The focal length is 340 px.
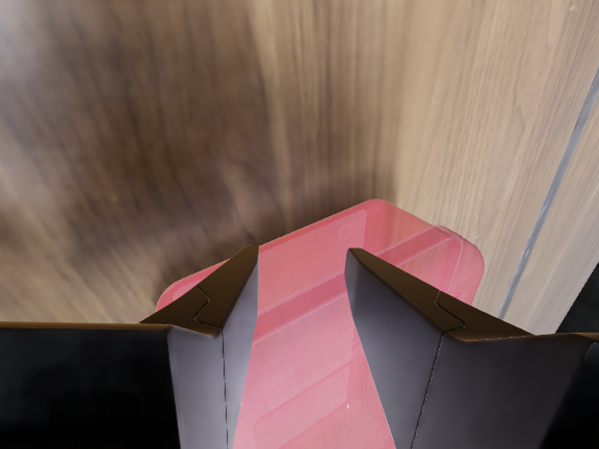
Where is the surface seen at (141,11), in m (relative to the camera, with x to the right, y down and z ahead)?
(-0.039, -0.053, 0.082)

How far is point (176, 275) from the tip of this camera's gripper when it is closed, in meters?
0.050

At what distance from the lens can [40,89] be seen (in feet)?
0.252

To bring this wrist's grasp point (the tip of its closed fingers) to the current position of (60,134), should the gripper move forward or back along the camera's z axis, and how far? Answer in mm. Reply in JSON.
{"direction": "back", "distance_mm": 28}

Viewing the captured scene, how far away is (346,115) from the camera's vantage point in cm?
13.7

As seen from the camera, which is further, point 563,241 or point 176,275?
point 563,241

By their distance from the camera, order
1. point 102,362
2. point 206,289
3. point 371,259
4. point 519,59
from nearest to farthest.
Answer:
point 102,362 < point 206,289 < point 371,259 < point 519,59

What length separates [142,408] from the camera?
37 millimetres

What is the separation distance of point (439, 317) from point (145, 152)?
8.7 centimetres

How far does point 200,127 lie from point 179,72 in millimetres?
17

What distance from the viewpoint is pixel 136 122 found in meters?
0.093

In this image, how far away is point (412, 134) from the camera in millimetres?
166

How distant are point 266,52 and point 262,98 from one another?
0.014 metres

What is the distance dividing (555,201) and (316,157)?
0.285 m

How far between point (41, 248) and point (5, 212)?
14 mm

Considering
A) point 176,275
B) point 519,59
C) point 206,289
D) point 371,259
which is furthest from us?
point 519,59

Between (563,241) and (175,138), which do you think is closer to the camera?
(175,138)

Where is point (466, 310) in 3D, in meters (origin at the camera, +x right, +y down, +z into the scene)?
(0.031, 0.016, 0.069)

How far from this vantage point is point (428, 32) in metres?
0.141

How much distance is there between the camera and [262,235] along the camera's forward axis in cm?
14.2

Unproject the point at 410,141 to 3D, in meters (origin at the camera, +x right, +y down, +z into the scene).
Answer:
(0.051, -0.039, 0.168)

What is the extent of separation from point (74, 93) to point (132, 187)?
1.17 inches

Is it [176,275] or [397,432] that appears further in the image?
[176,275]

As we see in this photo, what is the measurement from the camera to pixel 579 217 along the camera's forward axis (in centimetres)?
39.4

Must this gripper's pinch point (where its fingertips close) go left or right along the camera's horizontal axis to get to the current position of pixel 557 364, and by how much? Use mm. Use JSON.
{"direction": "right", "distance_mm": 27}

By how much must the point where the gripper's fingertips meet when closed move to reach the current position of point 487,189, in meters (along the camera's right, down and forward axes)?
(0.121, -0.035, 0.128)

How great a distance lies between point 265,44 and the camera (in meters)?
0.104
